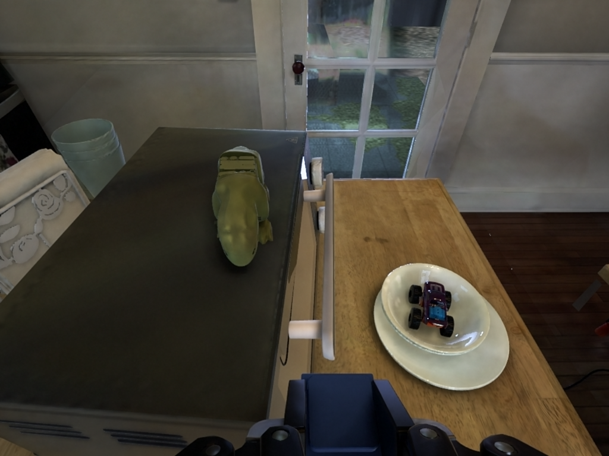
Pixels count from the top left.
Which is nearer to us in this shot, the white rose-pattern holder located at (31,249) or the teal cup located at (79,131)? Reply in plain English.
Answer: Pretty sure it's the white rose-pattern holder.
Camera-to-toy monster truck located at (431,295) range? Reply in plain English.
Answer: I'd say 40.8 centimeters.
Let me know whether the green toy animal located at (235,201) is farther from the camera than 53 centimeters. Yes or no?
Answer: No.
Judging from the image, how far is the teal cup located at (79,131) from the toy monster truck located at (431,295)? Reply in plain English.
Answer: Straight line: 62.8 centimeters.
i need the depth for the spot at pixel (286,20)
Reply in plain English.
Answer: Roughly 134.5 centimeters from the viewpoint.
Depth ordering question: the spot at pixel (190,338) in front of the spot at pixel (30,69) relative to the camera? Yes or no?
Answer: Yes.
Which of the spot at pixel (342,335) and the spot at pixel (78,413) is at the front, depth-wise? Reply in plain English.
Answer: The spot at pixel (78,413), by the look of it.
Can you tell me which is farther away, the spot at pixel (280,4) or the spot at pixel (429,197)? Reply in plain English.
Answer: The spot at pixel (280,4), I'd say.
